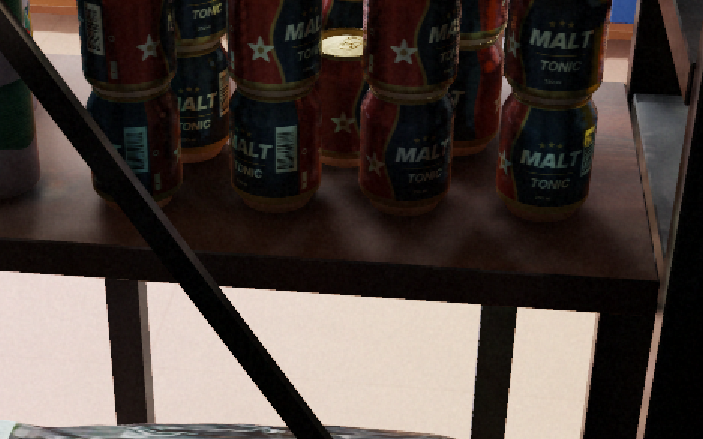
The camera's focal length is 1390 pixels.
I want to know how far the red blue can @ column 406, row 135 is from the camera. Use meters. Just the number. 0.947
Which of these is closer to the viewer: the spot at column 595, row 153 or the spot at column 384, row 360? spot at column 595, row 153
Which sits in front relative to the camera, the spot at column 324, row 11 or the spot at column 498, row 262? spot at column 498, row 262
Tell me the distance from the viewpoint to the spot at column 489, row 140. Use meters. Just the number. 1.065
